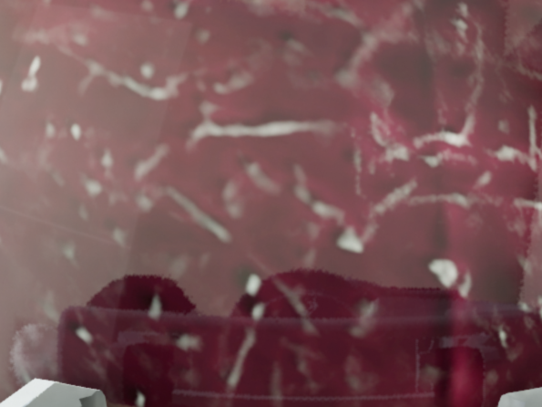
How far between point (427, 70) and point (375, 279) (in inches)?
2.01

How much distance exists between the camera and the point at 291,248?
0.106 metres

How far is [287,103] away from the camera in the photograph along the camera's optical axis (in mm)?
109

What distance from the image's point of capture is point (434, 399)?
100 millimetres

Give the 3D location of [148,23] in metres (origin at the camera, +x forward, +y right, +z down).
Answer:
(0.113, -0.032, -0.045)

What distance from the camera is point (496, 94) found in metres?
0.106

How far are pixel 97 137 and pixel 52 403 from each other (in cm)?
6.3

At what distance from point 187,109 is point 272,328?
54mm

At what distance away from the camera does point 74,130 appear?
0.367ft

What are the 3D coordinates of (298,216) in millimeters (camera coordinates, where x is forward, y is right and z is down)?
(106, 6, 3)

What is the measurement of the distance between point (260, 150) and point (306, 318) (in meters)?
0.039

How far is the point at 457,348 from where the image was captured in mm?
101

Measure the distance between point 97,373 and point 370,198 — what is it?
0.077 metres

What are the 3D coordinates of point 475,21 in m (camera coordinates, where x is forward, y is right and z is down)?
(0.108, 0.052, -0.046)

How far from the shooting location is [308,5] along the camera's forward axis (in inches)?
4.36

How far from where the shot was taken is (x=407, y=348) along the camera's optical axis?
0.102 m

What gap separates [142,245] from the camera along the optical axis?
0.108 meters

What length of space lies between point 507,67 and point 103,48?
104mm
